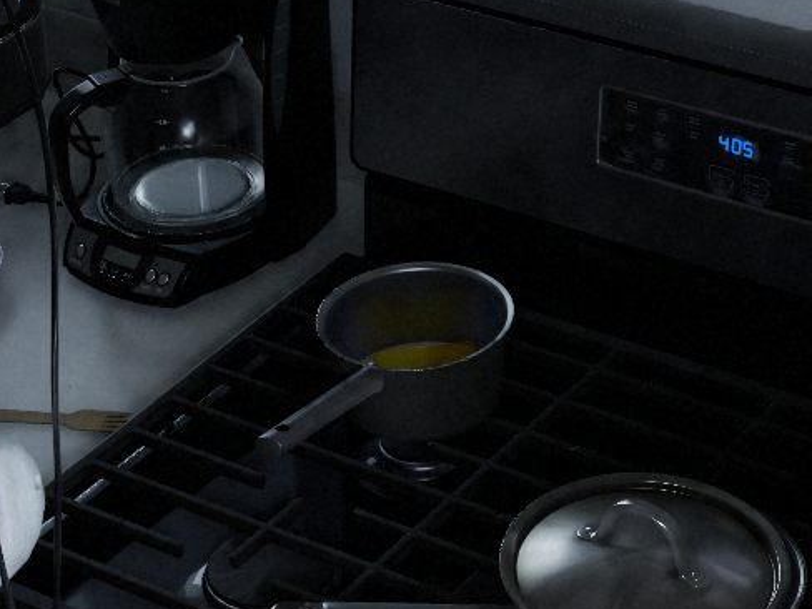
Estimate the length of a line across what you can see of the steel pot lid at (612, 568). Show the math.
Physical size ≈ 19.6 cm
Edge pixels: (499, 568), (790, 568)
Size in pixels = 790 − 499 = 291 px
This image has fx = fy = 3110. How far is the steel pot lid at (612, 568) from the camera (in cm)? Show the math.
Distance from the camera = focal length × physical size / size in pixels = 3110 × 19.6 / 291 = 209.5 cm
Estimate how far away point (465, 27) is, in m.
2.533
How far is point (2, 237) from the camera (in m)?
2.838
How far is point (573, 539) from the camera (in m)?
2.118
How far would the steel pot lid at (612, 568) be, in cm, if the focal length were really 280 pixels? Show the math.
Distance from the camera = focal length × physical size / size in pixels = 280 × 19.6 / 291 = 18.9 cm
